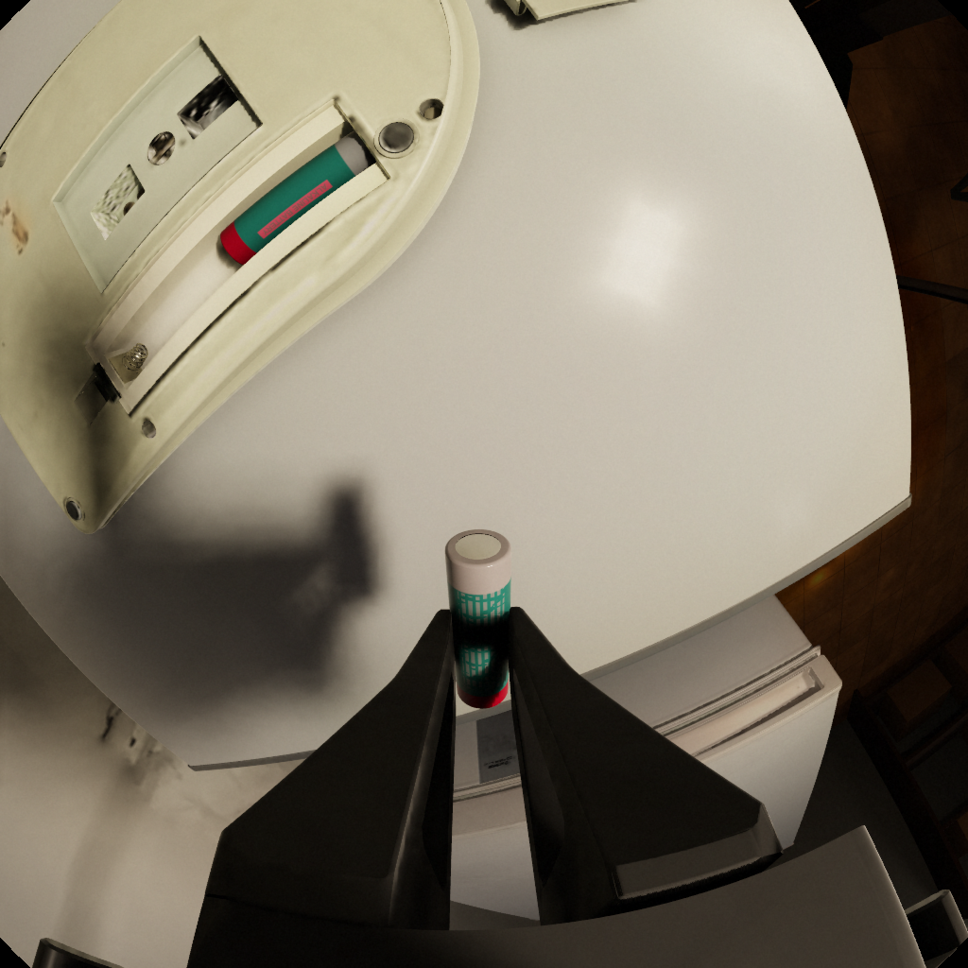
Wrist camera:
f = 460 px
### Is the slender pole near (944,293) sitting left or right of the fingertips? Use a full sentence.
Relative to the gripper, the slender pole near (944,293) is on the right.

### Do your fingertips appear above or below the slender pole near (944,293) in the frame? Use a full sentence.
In the frame, the fingertips are below the slender pole near (944,293).

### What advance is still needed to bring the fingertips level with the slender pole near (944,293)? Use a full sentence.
Projected onto the approach axis, the distance from the fingertips to the slender pole near (944,293) comes to 9.8 centimeters.

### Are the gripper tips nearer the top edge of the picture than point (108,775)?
Yes.

